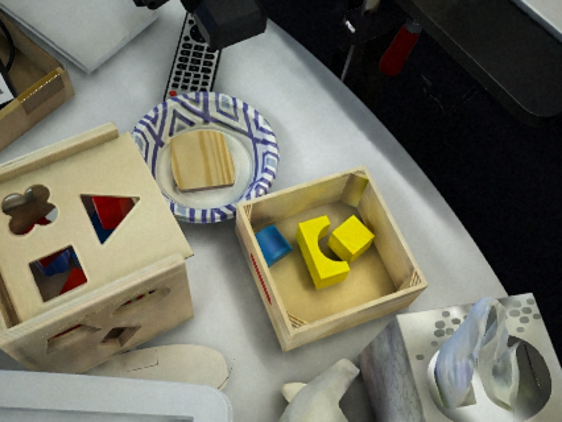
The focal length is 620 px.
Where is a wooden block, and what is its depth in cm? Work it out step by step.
Position in the image: (201, 154)
Opposite edges: (171, 164), (232, 157)
Apparent span = sqrt((232 - 171)**2 + (164 - 157)**2) = 61 px
True span ~ 6.3 cm
Distance = focal length * true span / apparent span = 620 * 6.3 / 61 = 64.0 cm
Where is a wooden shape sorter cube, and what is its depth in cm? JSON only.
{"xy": [144, 261], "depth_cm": 46.3}
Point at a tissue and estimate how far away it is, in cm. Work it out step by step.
Position in the image: (478, 325)
Opposite edges: (439, 350), (515, 357)
Apparent span = sqrt((515 - 439)**2 + (357 - 350)**2) = 76 px
True span ~ 5.1 cm
Distance = focal length * true span / apparent span = 620 * 5.1 / 76 = 41.6 cm
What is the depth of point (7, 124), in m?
0.624
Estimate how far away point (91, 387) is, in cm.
42.9
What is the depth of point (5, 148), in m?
0.648
